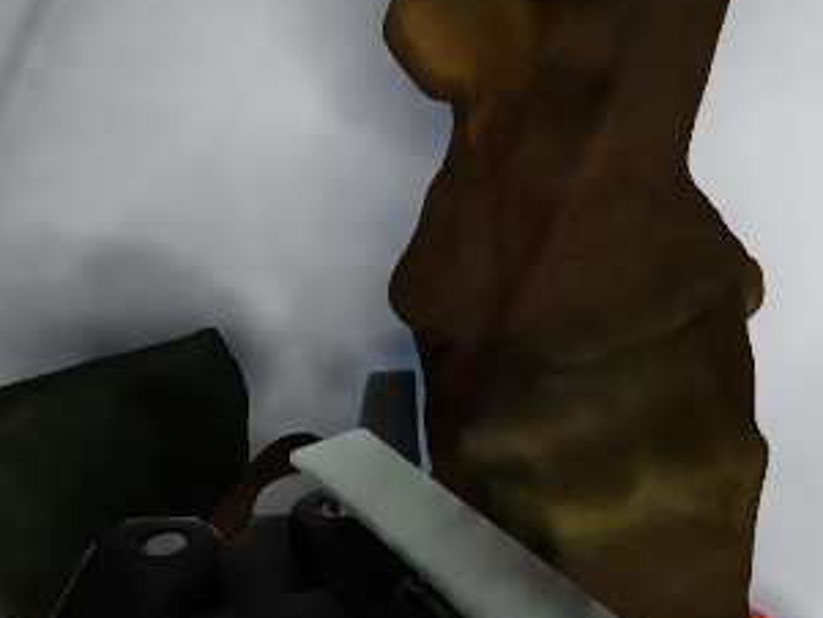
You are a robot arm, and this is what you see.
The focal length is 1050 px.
In this image, how far are the gripper's fingertips from pixel (329, 113)?
Answer:
7.6 centimeters
Would the gripper still be short of pixel (31, 36) after advancing 4.8 centimeters in the direction it points? Yes or no?
Answer:
No
Tell me the sideways offset of pixel (31, 36) relative to the end effector.
Answer:
Left by 10.3 centimeters
